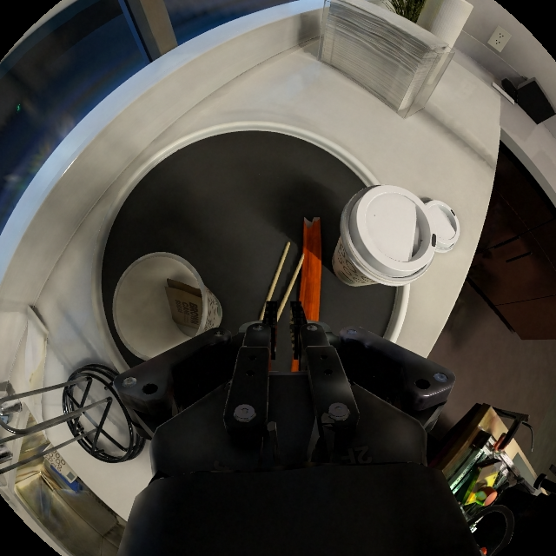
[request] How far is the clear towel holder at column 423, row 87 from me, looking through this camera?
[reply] Roughly 11.4 inches.
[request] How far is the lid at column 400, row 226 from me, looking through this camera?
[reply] Roughly 6.8 inches.
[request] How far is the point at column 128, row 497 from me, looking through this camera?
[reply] Roughly 9.5 inches.
